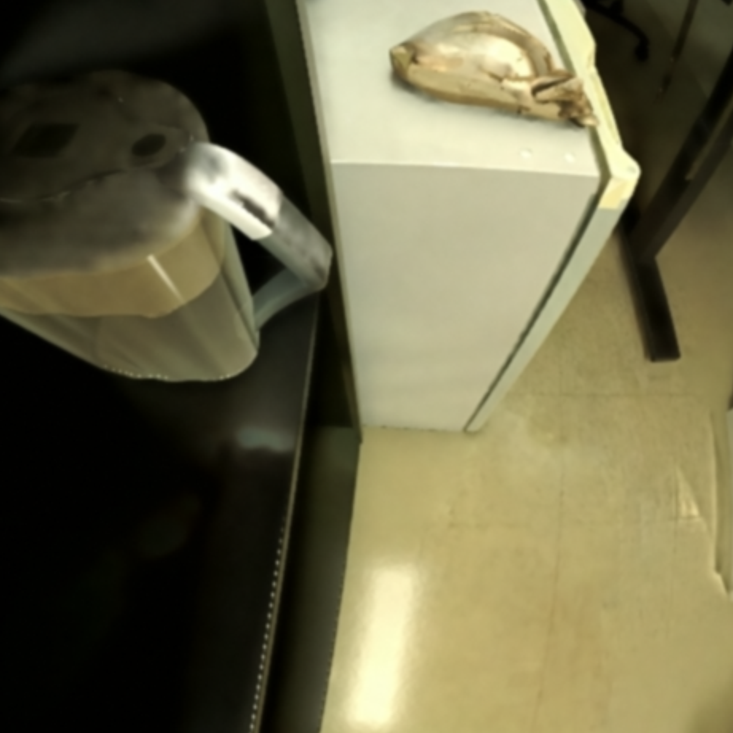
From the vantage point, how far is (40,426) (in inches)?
15.45

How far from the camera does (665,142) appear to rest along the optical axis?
1400mm

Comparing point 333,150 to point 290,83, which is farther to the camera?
point 333,150

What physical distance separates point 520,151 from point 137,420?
377 mm

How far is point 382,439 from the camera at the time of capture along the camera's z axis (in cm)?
112.2

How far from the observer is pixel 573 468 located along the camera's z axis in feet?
3.547

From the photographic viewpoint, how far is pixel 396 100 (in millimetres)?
368

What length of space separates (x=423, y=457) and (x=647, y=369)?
0.608 metres

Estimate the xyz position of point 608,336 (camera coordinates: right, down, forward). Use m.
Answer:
(0.614, -0.053, 1.183)

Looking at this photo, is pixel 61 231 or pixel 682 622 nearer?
pixel 61 231

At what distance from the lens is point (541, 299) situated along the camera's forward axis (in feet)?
1.769

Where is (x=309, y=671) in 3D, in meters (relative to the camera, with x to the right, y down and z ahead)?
(-0.089, 0.627, 0.900)

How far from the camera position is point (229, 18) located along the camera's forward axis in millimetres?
212

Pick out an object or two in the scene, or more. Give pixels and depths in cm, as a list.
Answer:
- crumpled bag (500, 69): 31.9 cm
- pitcher lid (59, 180): 19.4 cm

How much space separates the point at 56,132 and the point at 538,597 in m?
1.140

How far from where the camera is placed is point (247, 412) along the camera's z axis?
397mm

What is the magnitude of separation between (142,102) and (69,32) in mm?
82

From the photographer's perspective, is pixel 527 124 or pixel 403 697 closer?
pixel 527 124
